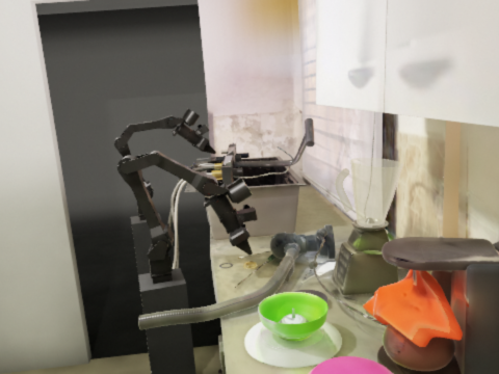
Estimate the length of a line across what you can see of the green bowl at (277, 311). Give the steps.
True span ~ 14.5 cm
Edges: (260, 316), (326, 316)
Span in pixels = 326 - 260 = 66 px
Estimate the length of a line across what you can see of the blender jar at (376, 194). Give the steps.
True span ~ 20.2 cm
Edges: (376, 157), (376, 227)
Span in pixels = 227 - 157 = 70 px
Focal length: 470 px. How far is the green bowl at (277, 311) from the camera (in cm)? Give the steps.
Depth = focal length * true span / span in pixels = 470 * 14.5 / 66 = 103.3 cm
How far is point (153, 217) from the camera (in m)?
1.438
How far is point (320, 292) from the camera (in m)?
1.274
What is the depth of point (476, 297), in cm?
79.6
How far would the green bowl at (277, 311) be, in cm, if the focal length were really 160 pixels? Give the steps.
Depth = focal length * true span / span in pixels = 160 * 14.5 / 66 = 35.2 cm
